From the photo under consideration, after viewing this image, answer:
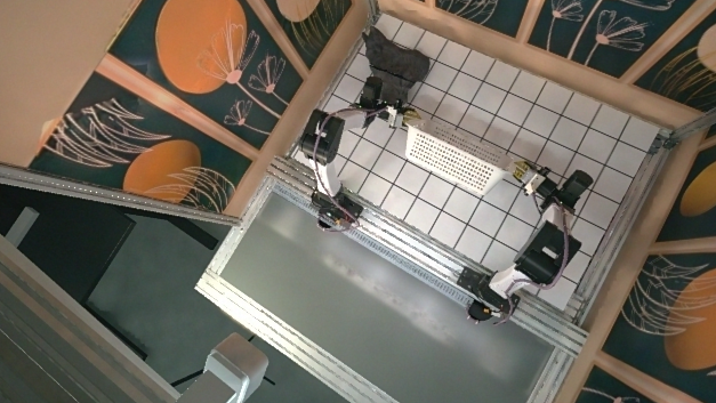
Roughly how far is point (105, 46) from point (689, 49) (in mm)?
1352

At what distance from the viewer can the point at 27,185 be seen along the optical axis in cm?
68.8

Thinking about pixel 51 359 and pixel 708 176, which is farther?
pixel 708 176

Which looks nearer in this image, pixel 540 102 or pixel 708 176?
pixel 708 176

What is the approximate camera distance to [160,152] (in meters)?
0.943

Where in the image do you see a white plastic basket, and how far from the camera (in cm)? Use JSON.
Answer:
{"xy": [491, 178], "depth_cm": 98.7}

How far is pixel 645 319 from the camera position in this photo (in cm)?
84.7

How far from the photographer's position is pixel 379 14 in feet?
4.727

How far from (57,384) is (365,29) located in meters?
1.500

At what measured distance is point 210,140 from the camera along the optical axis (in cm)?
107.4

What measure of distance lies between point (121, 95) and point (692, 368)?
4.200 ft

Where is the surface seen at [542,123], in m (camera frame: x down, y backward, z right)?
(-0.277, -1.204, 0.660)

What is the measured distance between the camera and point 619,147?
1135mm

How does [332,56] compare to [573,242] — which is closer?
[573,242]

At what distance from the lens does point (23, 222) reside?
163.4cm

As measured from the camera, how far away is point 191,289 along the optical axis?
88.64 inches

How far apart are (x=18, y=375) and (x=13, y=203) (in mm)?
1847

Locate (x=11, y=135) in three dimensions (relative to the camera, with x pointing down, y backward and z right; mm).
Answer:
(-119, -657, -607)
